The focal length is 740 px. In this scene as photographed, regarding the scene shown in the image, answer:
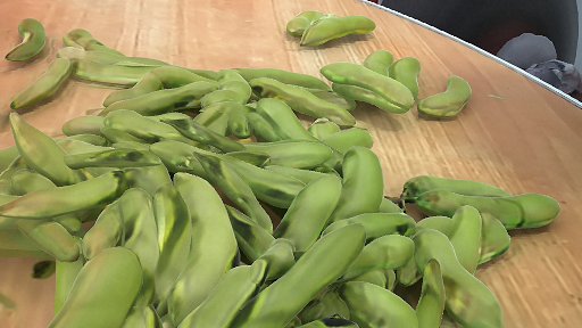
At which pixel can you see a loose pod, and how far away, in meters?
(292, 295), 0.187 meters

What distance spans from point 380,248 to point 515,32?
143.1 cm

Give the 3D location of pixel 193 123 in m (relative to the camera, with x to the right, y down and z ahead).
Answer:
(-0.034, -0.014, 0.263)

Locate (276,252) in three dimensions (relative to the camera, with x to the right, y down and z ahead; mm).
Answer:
(-4, 24, 205)

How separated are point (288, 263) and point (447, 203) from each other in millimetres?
85

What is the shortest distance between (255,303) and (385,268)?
0.166 ft

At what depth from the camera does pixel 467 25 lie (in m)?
1.50

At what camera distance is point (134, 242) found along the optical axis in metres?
0.21

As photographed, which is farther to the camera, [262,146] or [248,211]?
[262,146]

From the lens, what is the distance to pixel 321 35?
41.5 cm

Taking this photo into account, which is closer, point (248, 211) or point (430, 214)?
point (248, 211)

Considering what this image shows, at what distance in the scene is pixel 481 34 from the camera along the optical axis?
59.69 inches

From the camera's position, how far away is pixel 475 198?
267 mm

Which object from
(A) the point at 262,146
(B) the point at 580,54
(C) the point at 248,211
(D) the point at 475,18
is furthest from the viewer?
(B) the point at 580,54

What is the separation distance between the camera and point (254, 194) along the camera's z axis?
0.24 m

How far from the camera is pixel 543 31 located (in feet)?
5.24

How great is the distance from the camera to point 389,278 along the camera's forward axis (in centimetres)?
21.7

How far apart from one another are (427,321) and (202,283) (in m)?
0.06
